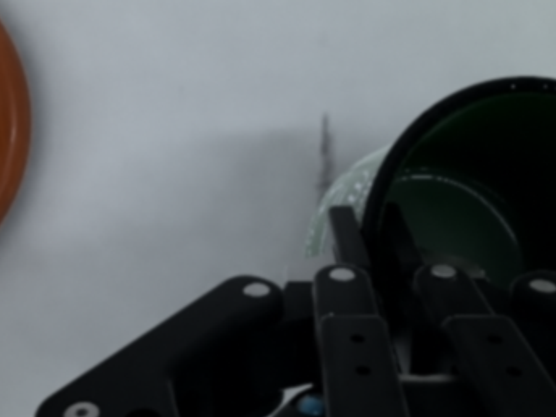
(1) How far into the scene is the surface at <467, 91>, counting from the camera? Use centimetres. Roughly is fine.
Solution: 20
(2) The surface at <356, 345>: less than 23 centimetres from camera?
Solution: Yep.
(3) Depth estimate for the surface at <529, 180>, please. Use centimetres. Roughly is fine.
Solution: 26
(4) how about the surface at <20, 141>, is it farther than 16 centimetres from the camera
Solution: Yep.
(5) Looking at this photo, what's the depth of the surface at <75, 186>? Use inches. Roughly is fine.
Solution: 12
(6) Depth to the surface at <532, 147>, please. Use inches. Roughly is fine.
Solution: 10
